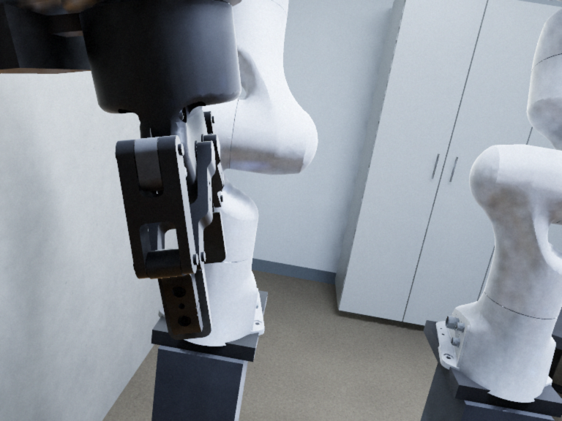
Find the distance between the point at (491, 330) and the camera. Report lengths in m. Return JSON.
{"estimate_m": 0.68}
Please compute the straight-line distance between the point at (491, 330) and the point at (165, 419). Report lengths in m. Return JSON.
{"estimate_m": 0.56}
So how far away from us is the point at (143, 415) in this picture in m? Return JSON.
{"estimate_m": 1.69}
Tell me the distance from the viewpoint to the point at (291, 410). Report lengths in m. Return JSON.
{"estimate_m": 1.84}
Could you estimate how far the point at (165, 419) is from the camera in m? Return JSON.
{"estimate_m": 0.73}
